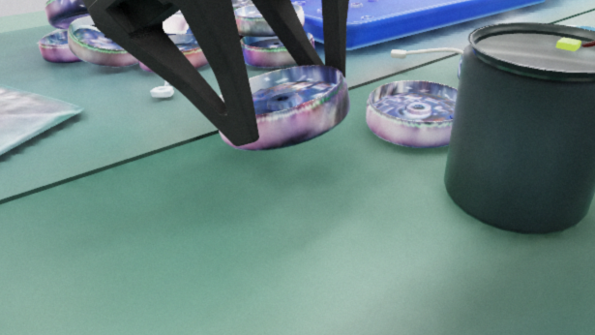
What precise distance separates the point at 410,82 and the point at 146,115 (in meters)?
0.177

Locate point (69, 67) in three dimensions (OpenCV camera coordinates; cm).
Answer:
(-20.2, -8.9, 42.7)

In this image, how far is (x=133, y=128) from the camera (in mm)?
301

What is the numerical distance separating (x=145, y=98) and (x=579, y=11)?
1.535 feet

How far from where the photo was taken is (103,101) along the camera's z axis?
346mm

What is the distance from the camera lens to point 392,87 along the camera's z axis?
12.03 inches

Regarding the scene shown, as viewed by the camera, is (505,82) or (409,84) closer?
(505,82)

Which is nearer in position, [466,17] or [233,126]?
[233,126]

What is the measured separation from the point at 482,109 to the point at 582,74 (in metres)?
0.038

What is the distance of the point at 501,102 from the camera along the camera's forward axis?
0.178m

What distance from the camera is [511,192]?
19.2 cm

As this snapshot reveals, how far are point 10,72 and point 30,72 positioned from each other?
0.064ft

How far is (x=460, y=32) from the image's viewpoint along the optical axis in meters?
0.455

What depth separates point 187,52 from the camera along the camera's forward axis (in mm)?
384

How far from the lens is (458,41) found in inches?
16.87

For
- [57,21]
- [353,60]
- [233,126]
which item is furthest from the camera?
[57,21]

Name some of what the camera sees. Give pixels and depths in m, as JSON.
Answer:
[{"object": "black cylindrical container", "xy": [539, 81], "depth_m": 0.169}, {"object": "blue plastic tray", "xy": [454, 2], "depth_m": 0.446}]

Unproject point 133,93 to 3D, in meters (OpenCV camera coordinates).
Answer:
(-0.122, -0.055, 0.357)
